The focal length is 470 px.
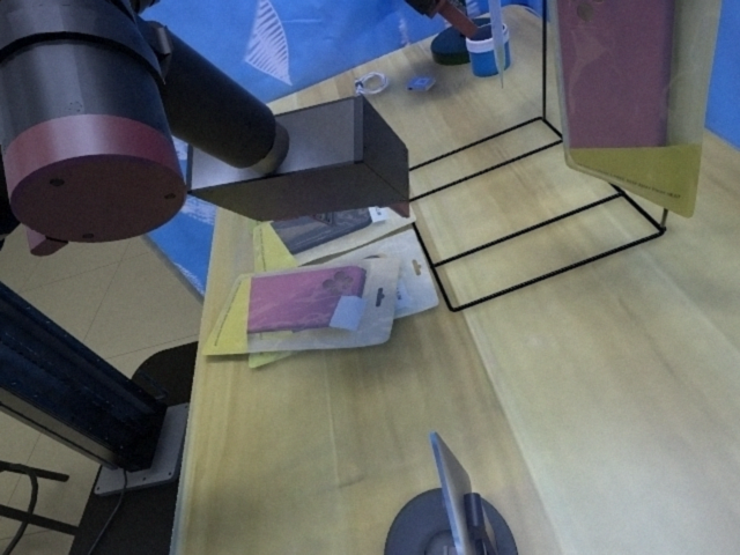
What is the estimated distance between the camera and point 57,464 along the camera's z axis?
1488 millimetres

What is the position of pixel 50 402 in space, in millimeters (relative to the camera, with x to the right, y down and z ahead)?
(-520, 204, 760)

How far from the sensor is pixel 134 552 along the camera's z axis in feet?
2.84

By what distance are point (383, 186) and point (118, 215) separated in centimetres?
18.7

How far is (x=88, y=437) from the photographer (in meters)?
0.82

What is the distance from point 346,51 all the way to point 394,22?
0.11 meters

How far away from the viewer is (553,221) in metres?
0.48

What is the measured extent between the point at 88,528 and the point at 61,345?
39.5 centimetres

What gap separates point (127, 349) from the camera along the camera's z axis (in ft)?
5.76

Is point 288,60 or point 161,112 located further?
point 288,60

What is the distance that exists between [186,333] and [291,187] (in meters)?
1.54

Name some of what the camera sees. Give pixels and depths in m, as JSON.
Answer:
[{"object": "pink phone case packet", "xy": [273, 297], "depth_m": 0.525}, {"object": "black wire rack", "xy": [648, 216], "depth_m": 0.447}]

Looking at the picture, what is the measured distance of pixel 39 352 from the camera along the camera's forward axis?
31.74 inches

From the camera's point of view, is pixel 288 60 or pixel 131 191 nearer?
pixel 131 191

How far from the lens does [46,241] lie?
0.17 metres

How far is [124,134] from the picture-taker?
148 mm

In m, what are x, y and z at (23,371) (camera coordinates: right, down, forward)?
(-0.570, 0.155, 0.769)

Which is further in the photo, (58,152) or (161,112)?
(161,112)
